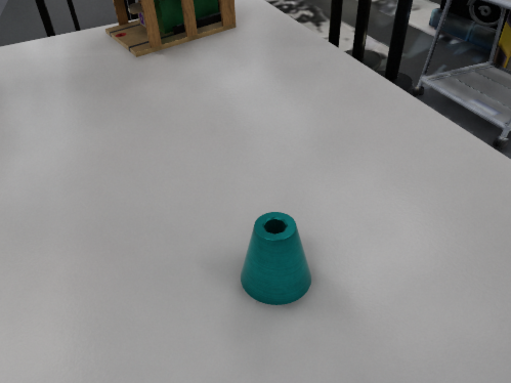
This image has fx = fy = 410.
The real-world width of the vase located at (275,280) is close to 4.0 cm.
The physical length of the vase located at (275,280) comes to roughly 6.2 cm.
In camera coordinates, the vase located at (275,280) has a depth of 26.4 cm.
